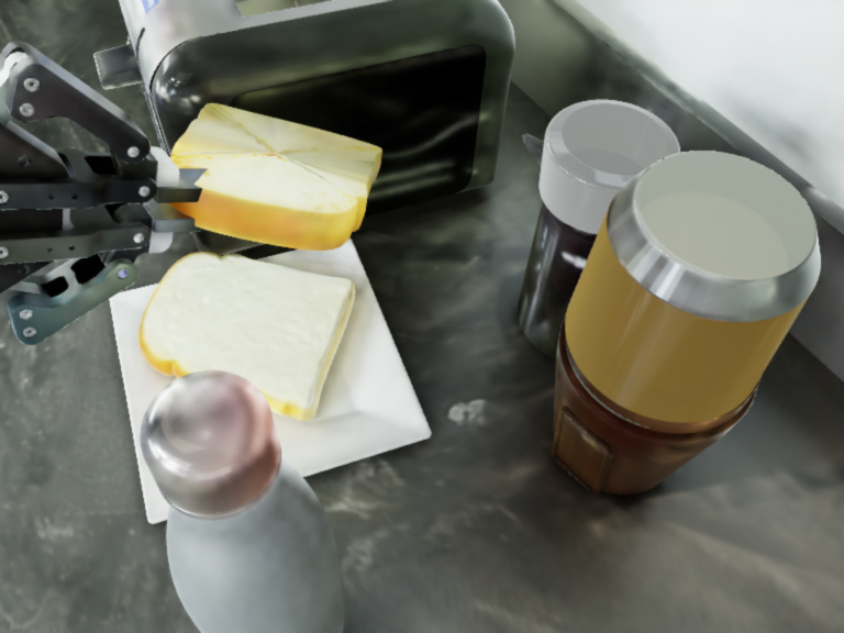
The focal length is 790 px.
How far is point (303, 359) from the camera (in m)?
0.54
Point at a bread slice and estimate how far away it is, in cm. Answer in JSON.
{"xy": [275, 177], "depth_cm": 39.2}
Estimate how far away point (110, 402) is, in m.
0.54
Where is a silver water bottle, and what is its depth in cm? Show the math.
Location: (259, 519)
Endpoints: (167, 526), (313, 491)
Size in pixels = sqrt((313 - 167)^2 + (526 - 491)^2) = 150 px
True size ≈ 5.6 cm
Distance = focal length * true size / size in pixels = 790 * 5.6 / 150 = 29.5 cm
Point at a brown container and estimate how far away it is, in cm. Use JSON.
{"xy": [629, 462], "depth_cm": 45.5}
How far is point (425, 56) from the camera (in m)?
0.52
